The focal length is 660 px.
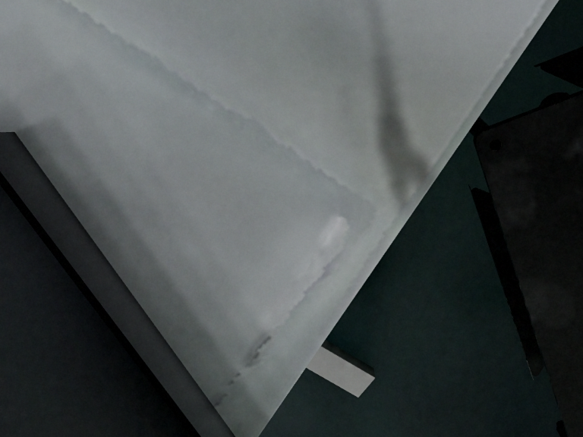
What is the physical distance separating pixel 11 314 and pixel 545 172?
23.55 inches

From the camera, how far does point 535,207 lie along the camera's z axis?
0.72 metres

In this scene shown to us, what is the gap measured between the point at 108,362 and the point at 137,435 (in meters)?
0.04

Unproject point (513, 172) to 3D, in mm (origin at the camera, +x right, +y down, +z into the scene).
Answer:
(236, -49, 705)

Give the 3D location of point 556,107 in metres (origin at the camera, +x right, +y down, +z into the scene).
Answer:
(0.271, -0.114, 0.678)

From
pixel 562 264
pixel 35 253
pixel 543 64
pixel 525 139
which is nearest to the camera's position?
pixel 35 253

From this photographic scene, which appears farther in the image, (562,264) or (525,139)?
(562,264)

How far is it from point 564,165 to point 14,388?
60.8cm

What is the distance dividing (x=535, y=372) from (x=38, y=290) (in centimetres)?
89.2

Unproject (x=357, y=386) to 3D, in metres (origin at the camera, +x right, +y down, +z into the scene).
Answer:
(0.112, 0.283, 1.115)

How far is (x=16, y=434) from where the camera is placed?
265 millimetres

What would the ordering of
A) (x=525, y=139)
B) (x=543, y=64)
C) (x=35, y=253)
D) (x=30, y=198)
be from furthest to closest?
(x=543, y=64) → (x=525, y=139) → (x=35, y=253) → (x=30, y=198)

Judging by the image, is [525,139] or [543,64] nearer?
[525,139]

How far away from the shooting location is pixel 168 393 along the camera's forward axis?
0.23 meters

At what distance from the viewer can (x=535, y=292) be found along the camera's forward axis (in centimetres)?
75.9

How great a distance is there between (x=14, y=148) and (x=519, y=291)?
32.60 inches

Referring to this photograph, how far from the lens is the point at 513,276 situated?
36.30 inches

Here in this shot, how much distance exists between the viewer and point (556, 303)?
0.76 metres

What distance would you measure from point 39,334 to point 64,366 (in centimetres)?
1.6

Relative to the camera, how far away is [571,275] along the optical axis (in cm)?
75.0

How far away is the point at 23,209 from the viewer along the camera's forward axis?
209 mm

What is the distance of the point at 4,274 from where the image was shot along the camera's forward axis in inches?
9.39

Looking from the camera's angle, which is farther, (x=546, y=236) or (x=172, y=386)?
(x=546, y=236)
